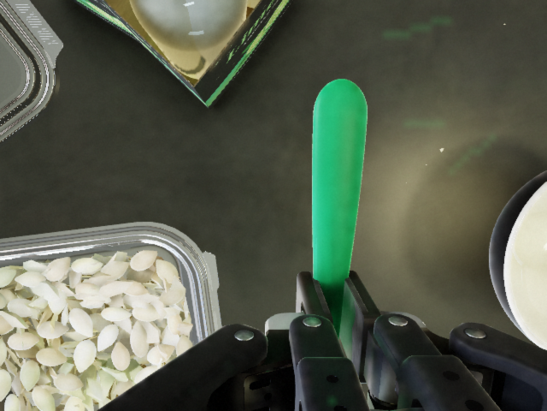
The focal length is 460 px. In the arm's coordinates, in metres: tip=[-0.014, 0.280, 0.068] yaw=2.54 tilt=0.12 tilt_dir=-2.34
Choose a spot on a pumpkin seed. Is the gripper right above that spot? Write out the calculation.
Pumpkin seed: at (17, 306)
Spot straight below the gripper: (286, 231)
Error right in the image ≈ -0.149 m
Error up in the image ≈ -0.036 m
Image right, in the arm's axes = (cos(yaw), sin(yaw)) = (cos(2.54), sin(2.54)) = (-0.824, 0.566)
Image up, in the arm's axes = (-sin(yaw), cos(yaw)) = (-0.566, -0.824)
Move = error right × image right + error up × image up = -0.149 × (-0.824, 0.566) + (-0.036) × (-0.566, -0.824) = (0.143, -0.055) m
New position = tip + move = (-0.014, 0.280) + (0.143, -0.055) = (0.129, 0.225) m
Distance to move = √(0.143² + (-0.055)²) = 0.153 m
Lined up (within 0.02 m)? 0.153 ≥ 0.02, so no
